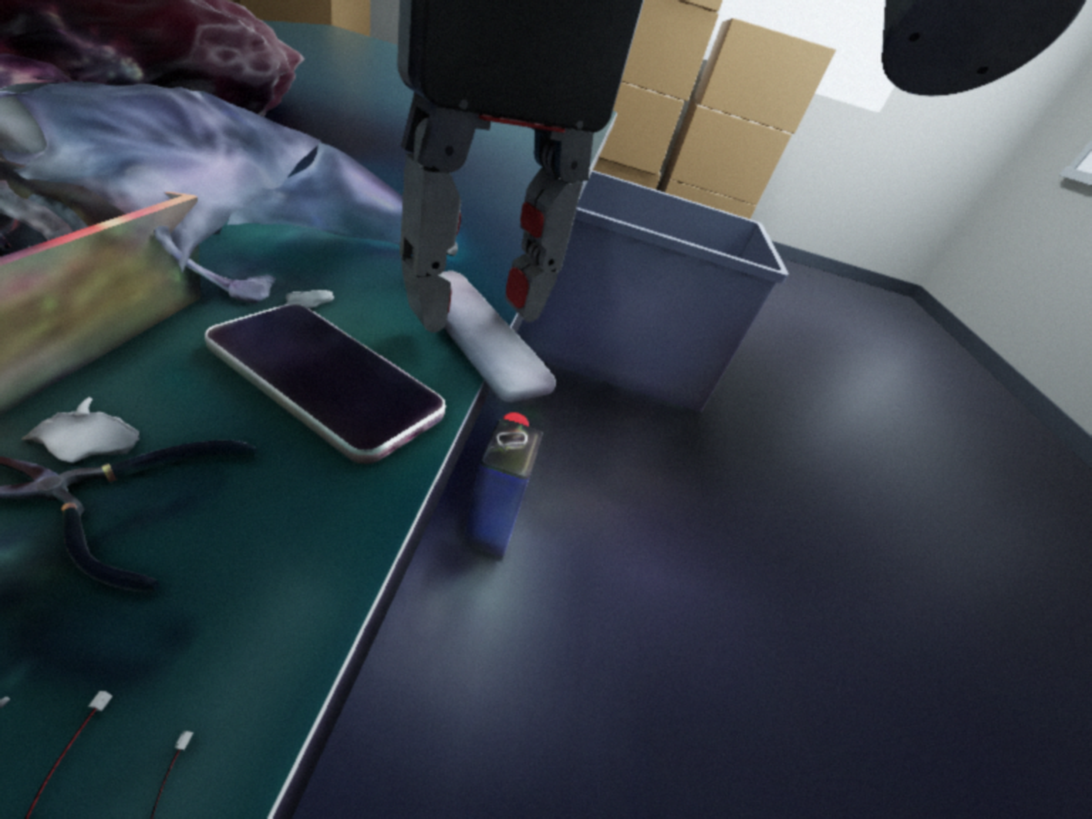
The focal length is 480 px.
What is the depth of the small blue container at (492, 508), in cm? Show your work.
Actual span: about 33.8 cm
Edges: (479, 550), (521, 415)
Span in pixels = sqrt((521 - 479)^2 + (550 - 415)^2) = 141 px
Distance from the camera = focal length * actual span / span in pixels = 480 * 33.8 / 141 = 115.1 cm
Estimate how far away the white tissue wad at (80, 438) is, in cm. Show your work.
Actual span: about 3.2 cm
Edges: (65, 460), (99, 412)
Span in pixels = sqrt((99 - 65)^2 + (460 - 412)^2) = 59 px
Distance from the camera = focal length * actual span / span in pixels = 480 * 3.2 / 59 = 26.0 cm
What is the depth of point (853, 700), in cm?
109.3
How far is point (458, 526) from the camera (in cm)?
119.9
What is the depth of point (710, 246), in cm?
200.5
